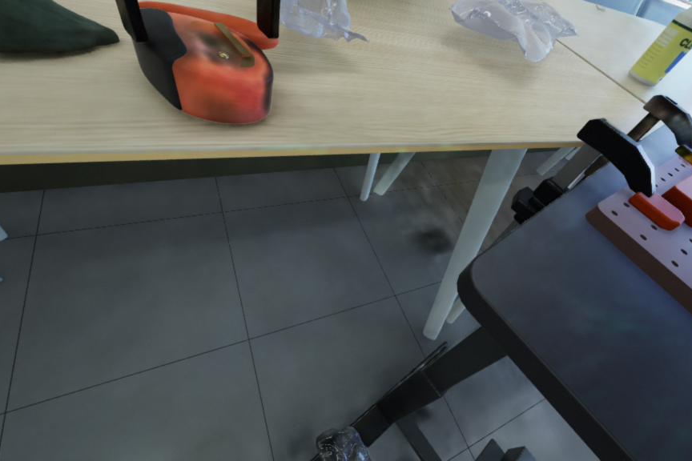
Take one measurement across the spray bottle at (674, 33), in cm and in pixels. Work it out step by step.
Actual size ≈ 6.8 cm
Edges: (666, 26), (691, 48)
Size in the image = √((691 - 666)² + (48 - 26)²) = 33 px
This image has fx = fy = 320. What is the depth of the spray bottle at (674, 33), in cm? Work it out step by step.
Distance from the camera = focal length · actual size / size in the image = 320 · 6.8 / 33 = 65.9 cm
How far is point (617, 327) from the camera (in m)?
0.19
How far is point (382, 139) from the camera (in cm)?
28.5
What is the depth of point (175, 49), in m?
0.21
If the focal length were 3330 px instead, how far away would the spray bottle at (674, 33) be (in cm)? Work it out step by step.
Distance from the camera = focal length · actual size / size in the image = 3330 · 6.8 / 33 = 686.2 cm
